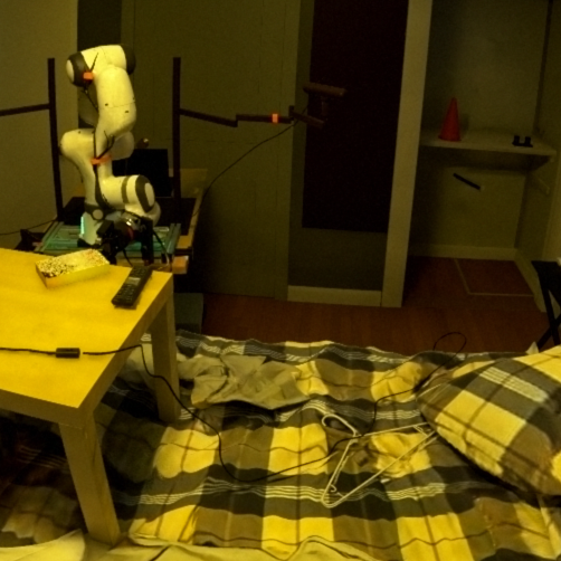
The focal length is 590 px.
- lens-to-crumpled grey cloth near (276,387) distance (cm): 167
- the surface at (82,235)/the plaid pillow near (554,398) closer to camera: plaid pillow near (554,398)
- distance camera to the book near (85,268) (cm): 140
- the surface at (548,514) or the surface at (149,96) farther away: surface at (149,96)
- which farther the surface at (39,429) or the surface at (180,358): surface at (180,358)
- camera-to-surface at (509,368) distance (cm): 144
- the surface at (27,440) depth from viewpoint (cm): 143
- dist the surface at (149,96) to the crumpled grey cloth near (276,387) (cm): 209
